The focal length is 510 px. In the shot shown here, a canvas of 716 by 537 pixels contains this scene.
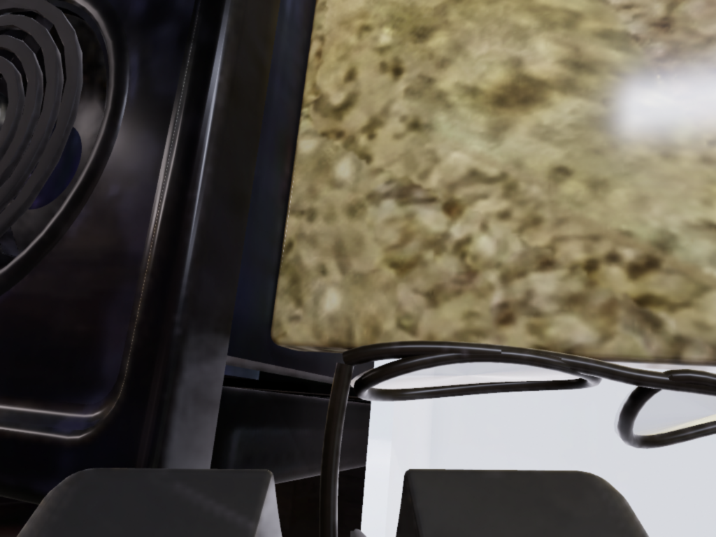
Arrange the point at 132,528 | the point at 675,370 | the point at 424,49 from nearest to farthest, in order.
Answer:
the point at 132,528
the point at 675,370
the point at 424,49

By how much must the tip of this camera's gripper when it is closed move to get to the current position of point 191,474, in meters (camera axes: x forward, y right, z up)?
(-0.100, -0.011, 0.060)

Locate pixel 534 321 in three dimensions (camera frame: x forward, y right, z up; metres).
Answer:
(0.186, 0.065, -0.019)

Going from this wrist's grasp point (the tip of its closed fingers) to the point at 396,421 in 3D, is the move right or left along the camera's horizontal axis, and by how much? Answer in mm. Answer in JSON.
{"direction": "right", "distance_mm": 23}

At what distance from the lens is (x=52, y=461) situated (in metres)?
0.167

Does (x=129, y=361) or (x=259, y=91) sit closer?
(x=129, y=361)

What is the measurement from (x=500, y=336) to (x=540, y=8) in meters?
0.144

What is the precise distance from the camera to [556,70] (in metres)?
0.210

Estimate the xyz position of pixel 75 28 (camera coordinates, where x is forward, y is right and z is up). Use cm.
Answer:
(26.1, -14.6, 12.4)

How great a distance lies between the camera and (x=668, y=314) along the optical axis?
171 mm

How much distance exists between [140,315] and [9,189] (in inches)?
3.78

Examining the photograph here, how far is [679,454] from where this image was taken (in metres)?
0.266

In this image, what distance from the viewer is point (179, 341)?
167mm

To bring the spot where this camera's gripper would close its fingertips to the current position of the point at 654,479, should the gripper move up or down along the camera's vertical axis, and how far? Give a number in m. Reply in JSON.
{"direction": "down", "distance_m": 0.032}

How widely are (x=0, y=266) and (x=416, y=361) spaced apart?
22.7 cm

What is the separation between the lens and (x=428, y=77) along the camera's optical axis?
0.762 ft

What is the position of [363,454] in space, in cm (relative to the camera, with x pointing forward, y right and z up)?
(36.2, 0.4, -13.2)

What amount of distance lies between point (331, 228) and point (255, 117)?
57 millimetres

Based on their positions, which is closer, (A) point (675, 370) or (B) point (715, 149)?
(A) point (675, 370)

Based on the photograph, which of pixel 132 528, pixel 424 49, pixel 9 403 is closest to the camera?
pixel 132 528

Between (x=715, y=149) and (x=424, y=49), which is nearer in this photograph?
(x=715, y=149)

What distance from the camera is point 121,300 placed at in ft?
0.612

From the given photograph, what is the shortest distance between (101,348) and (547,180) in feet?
0.588

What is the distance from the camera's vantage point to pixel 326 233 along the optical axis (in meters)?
0.229

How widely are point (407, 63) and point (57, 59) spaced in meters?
0.158

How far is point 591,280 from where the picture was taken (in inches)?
7.20

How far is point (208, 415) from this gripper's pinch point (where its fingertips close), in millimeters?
64
